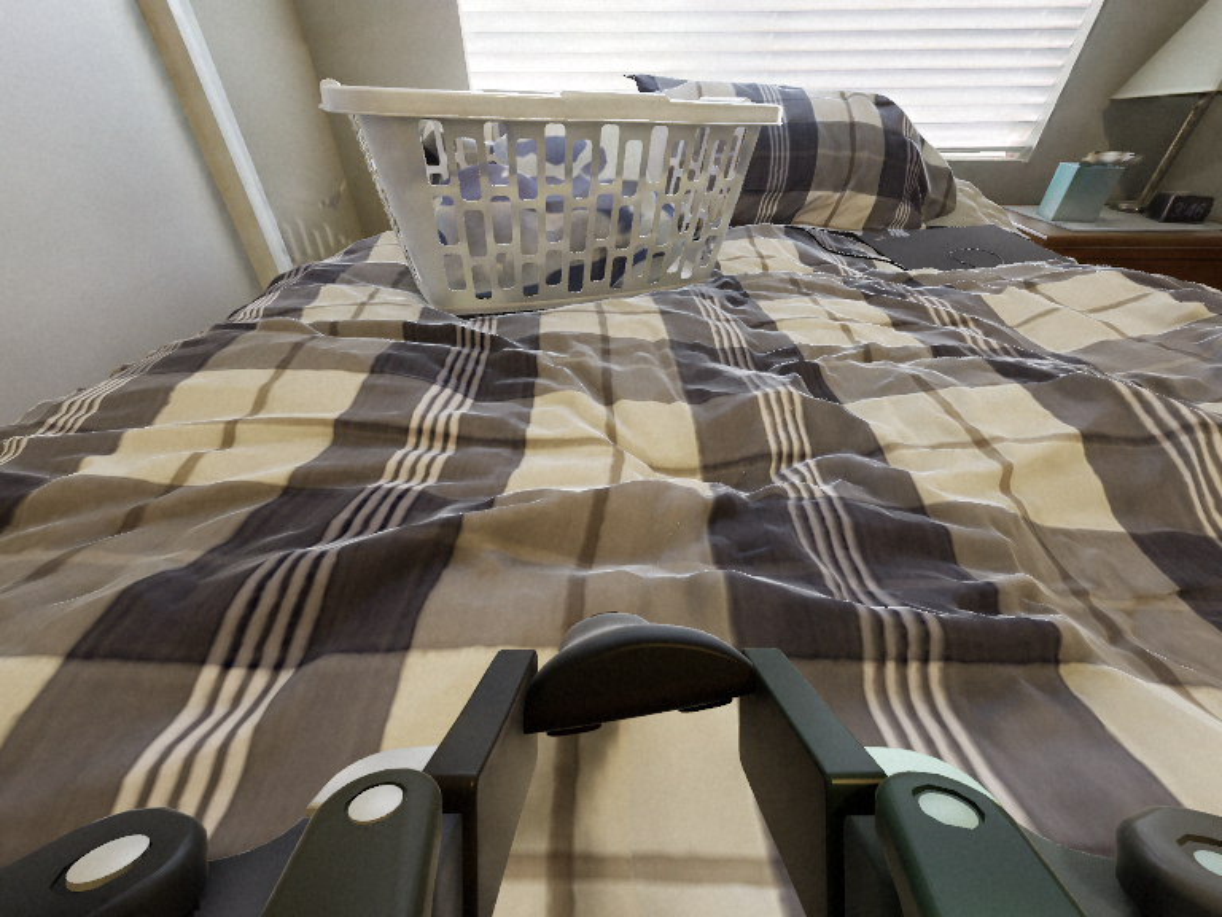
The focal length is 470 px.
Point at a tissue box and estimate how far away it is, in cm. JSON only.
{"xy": [1087, 182], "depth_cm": 129.1}
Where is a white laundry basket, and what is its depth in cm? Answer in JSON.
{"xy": [409, 193], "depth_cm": 54.0}
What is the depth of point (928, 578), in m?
0.283
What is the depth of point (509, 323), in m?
0.614
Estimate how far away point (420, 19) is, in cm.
132.8
